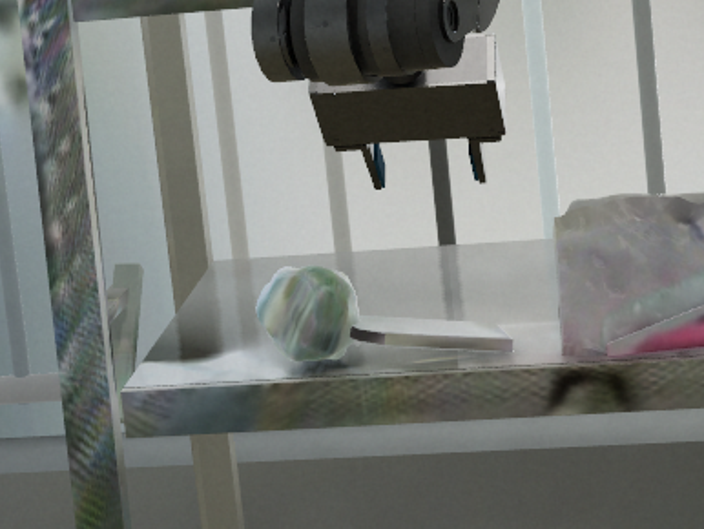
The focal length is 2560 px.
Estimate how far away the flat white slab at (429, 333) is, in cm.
251.3
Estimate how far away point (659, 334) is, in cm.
246.3
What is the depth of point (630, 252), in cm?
249.5
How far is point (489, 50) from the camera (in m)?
1.956
